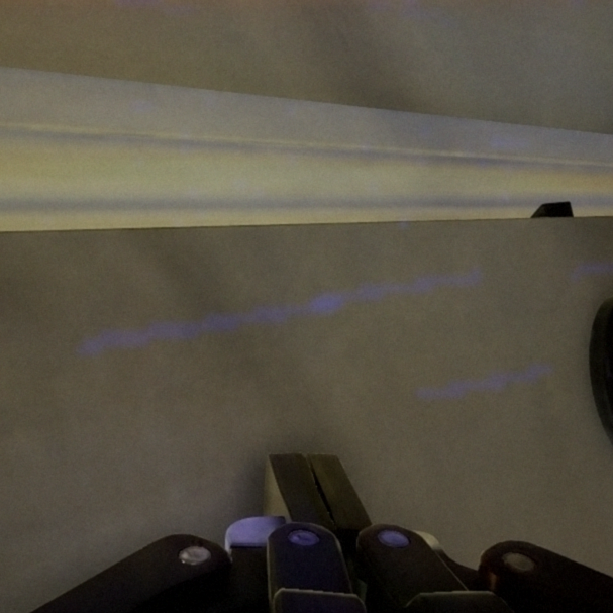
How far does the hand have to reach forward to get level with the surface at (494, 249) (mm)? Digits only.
80
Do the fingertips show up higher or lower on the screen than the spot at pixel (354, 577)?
higher
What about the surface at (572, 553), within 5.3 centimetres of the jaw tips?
no
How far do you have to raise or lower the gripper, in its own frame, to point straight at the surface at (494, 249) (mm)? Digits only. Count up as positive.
48
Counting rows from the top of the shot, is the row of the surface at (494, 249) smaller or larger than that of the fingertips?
smaller
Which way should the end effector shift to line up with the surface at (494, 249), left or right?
right
